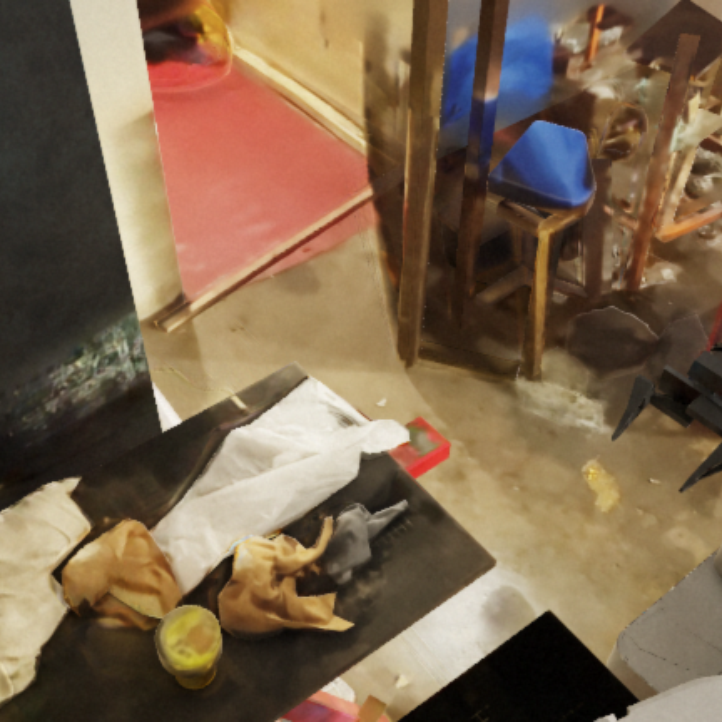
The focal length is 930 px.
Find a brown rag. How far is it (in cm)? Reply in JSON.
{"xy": [137, 582], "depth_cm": 106.7}
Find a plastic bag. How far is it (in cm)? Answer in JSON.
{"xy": [298, 475], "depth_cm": 115.0}
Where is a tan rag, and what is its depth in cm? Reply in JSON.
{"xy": [249, 604], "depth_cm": 102.2}
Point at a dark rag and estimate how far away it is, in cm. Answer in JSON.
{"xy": [363, 532], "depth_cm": 109.3}
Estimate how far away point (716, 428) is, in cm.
103.9
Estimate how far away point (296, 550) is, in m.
1.063
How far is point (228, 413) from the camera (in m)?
1.261
